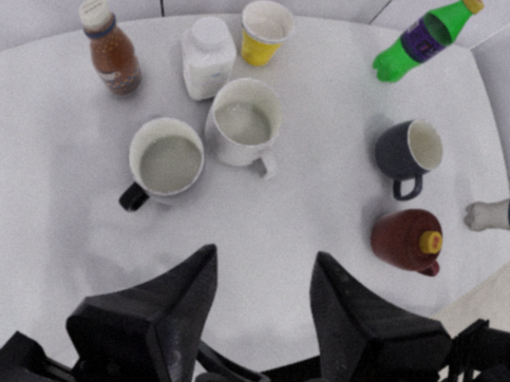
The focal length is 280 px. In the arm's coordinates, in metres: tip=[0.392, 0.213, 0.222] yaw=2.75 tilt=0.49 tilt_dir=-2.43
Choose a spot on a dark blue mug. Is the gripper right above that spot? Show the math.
Dark blue mug: at (410, 138)
Spot straight below the gripper: (222, 232)
Gap right in the image: about 0.299 m
Gap up in the image: about 0.170 m
Image right, in the arm's axes = (cos(yaw), sin(yaw)) = (cos(2.75), sin(2.75)) = (-0.924, 0.382)
Image up, in the arm's axes = (-sin(yaw), cos(yaw)) = (-0.382, -0.924)
Move = gap right * image right + gap up * image up = 0.299 * (-0.924, 0.382) + 0.170 * (-0.382, -0.924) = (-0.341, -0.043) m
New position = tip + move = (0.392, 0.213) + (-0.341, -0.043) = (0.051, 0.170) m
Length of the move = sqrt((-0.341)^2 + (-0.043)^2) = 0.344 m
Lined up (within 0.02 m)? 0.344 >= 0.02, so no
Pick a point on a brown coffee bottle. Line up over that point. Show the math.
Brown coffee bottle: at (120, 72)
Spot straight below the gripper: (222, 232)
Gap right in the image: about -0.153 m
Gap up in the image: about 0.176 m
Image right, in the arm's axes = (cos(yaw), sin(yaw)) = (cos(2.75), sin(2.75)) = (-0.924, 0.382)
Image up, in the arm's axes = (-sin(yaw), cos(yaw)) = (-0.382, -0.924)
Move = gap right * image right + gap up * image up = -0.153 * (-0.924, 0.382) + 0.176 * (-0.382, -0.924) = (0.074, -0.221) m
New position = tip + move = (0.392, 0.213) + (0.074, -0.221) = (0.466, -0.008) m
Length of the move = sqrt(0.074^2 + (-0.221)^2) = 0.233 m
Lined up to begin with (within 0.02 m)? 0.233 >= 0.02, so no
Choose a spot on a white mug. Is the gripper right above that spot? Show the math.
White mug: at (232, 117)
Spot straight below the gripper: (222, 232)
Gap right in the image: about -0.002 m
Gap up in the image: about 0.156 m
Image right, in the arm's axes = (cos(yaw), sin(yaw)) = (cos(2.75), sin(2.75)) = (-0.924, 0.382)
Image up, in the arm's axes = (-sin(yaw), cos(yaw)) = (-0.382, -0.924)
Move = gap right * image right + gap up * image up = -0.002 * (-0.924, 0.382) + 0.156 * (-0.382, -0.924) = (-0.058, -0.145) m
New position = tip + move = (0.392, 0.213) + (-0.058, -0.145) = (0.334, 0.068) m
Length of the move = sqrt((-0.058)^2 + (-0.145)^2) = 0.156 m
Lined up (within 0.02 m)? 0.156 >= 0.02, so no
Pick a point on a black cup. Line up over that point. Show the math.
Black cup: at (164, 145)
Spot straight below the gripper: (222, 232)
Gap right in the image: about -0.088 m
Gap up in the image: about 0.104 m
Image right, in the arm's axes = (cos(yaw), sin(yaw)) = (cos(2.75), sin(2.75)) = (-0.924, 0.382)
Image up, in the arm's axes = (-sin(yaw), cos(yaw)) = (-0.382, -0.924)
Move = gap right * image right + gap up * image up = -0.088 * (-0.924, 0.382) + 0.104 * (-0.382, -0.924) = (0.042, -0.130) m
New position = tip + move = (0.392, 0.213) + (0.042, -0.130) = (0.434, 0.083) m
Length of the move = sqrt(0.042^2 + (-0.130)^2) = 0.137 m
Lined up to begin with (within 0.02 m)? 0.137 >= 0.02, so no
